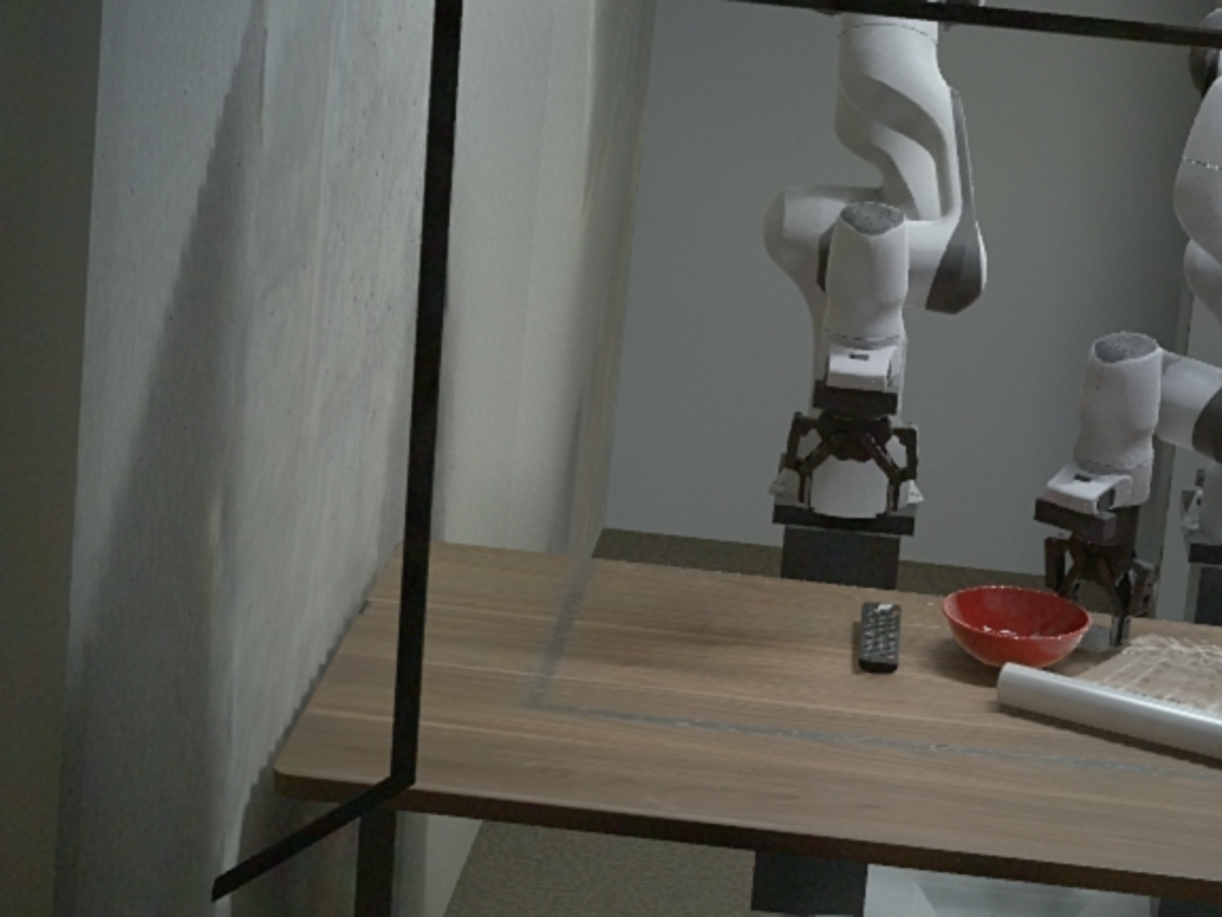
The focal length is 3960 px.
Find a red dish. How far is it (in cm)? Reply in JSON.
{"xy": [1002, 637], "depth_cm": 427.8}
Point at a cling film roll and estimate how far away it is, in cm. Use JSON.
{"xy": [1027, 695], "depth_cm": 420.5}
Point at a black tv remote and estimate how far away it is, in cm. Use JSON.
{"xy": [883, 637], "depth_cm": 434.7}
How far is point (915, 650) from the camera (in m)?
4.375
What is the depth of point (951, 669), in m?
4.327
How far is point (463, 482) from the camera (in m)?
5.241
